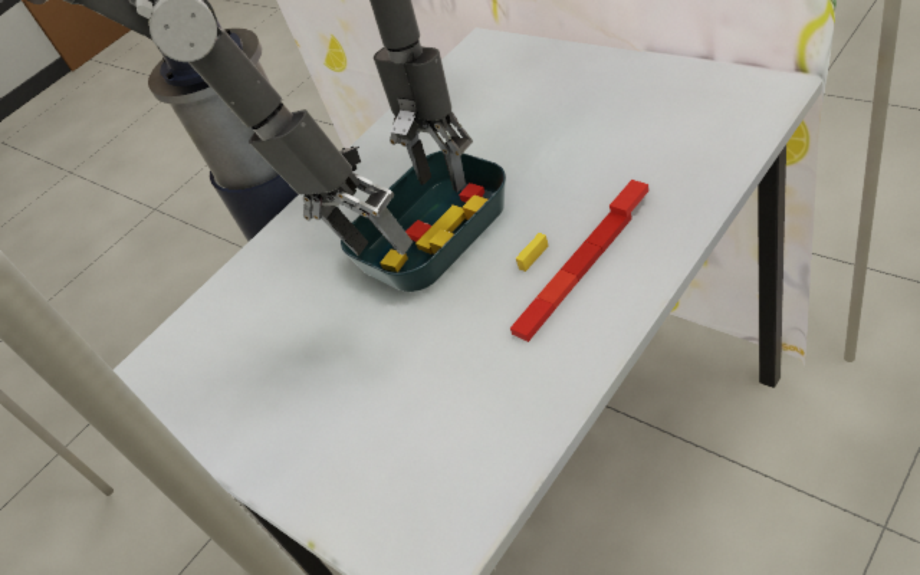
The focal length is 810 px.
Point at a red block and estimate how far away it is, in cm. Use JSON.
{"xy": [539, 312], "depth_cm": 103.7}
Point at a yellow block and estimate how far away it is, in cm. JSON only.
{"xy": [525, 255], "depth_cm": 110.2}
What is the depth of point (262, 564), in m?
0.457
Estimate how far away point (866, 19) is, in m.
2.508
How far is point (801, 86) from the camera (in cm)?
122.2
